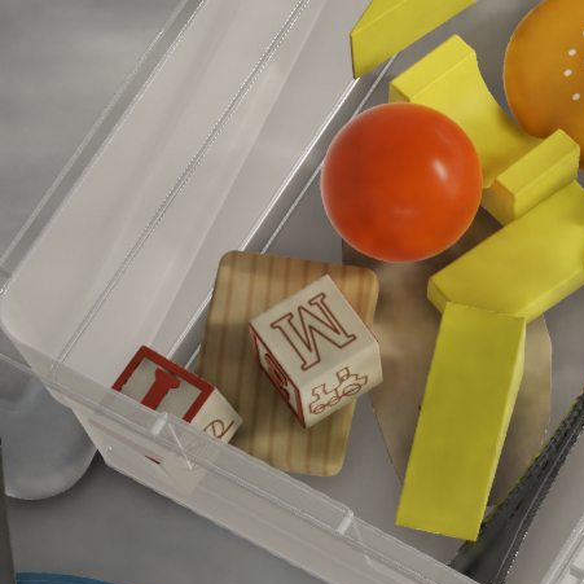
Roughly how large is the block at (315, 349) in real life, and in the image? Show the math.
Actual size ~ 4.0 cm
Edge pixels: (284, 299), (348, 402)
Size in pixels = sqrt((348 - 284)**2 + (402 - 299)**2) = 121 px
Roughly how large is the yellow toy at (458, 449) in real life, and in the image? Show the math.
Actual size ~ 7.2 cm
Edge pixels: (439, 533), (490, 311)
Size in pixels = sqrt((490 - 439)**2 + (533 - 311)**2) = 228 px
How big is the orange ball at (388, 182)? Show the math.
Actual size ~ 5.1 cm
Edge pixels: (321, 182), (482, 182)
Size in pixels = 482 - 321 = 161 px
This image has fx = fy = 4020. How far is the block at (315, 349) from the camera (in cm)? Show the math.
Distance from the camera = focal length * actual size / size in pixels = 4020 * 4.0 / 121 = 132.9 cm
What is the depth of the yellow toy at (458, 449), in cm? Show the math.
Distance from the camera = focal length * actual size / size in pixels = 4020 * 7.2 / 228 = 126.9 cm
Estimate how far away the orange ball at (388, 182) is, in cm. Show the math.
Distance from the camera = focal length * actual size / size in pixels = 4020 * 5.1 / 161 = 127.3 cm
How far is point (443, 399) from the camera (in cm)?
125.8
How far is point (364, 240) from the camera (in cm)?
127.5
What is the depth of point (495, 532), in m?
1.256
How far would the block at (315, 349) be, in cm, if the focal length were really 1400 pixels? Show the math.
Distance from the camera = focal length * actual size / size in pixels = 1400 * 4.0 / 121 = 46.3 cm
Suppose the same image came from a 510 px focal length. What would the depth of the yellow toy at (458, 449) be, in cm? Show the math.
Distance from the camera = focal length * actual size / size in pixels = 510 * 7.2 / 228 = 16.1 cm
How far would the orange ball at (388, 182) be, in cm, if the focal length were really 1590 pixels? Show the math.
Distance from the camera = focal length * actual size / size in pixels = 1590 * 5.1 / 161 = 50.4 cm
